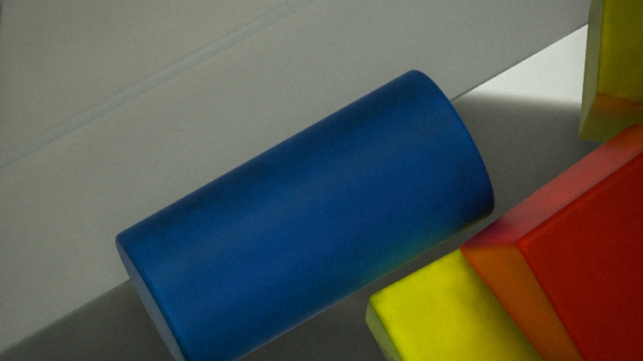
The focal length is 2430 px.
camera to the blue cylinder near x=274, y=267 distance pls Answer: Estimated at 16.2 in.
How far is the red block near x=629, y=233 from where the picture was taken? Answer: 15.4 in or so.
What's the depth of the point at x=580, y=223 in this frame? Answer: Its depth is about 15.3 in.
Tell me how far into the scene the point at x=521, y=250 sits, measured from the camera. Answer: It's about 15.2 in away.
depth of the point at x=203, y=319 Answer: Its depth is about 16.2 in.
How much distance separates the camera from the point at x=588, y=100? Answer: Estimated at 17.2 in.
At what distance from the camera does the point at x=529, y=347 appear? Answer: 16.6 in, roughly.
